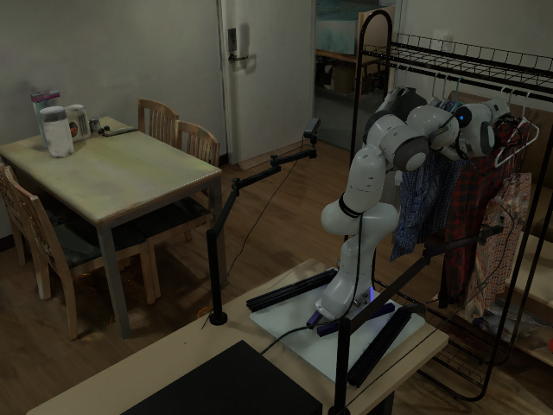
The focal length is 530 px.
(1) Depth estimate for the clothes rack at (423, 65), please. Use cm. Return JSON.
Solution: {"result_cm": 206}
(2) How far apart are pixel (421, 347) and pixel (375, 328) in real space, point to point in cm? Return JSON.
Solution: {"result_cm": 16}
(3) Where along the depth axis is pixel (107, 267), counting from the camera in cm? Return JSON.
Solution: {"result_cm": 268}
